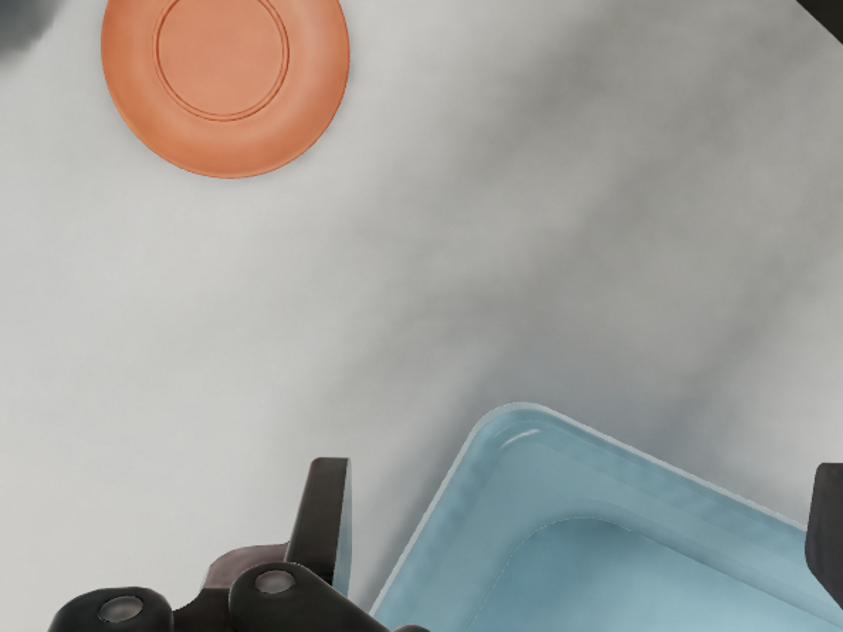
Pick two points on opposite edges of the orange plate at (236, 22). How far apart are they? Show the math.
Physical span ≈ 9.6 cm
Edges: (102, 64), (348, 64)
Apparent span = 348 - 102 = 246 px
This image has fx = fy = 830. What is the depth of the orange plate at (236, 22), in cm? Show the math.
Distance = focal length × physical span / apparent span = 830 × 9.6 / 246 = 32.4 cm
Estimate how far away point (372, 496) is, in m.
0.359
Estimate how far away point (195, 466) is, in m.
0.359
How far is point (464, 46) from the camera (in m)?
0.324
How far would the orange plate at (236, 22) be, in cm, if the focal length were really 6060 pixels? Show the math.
Distance = focal length × physical span / apparent span = 6060 × 9.6 / 246 = 236.5 cm
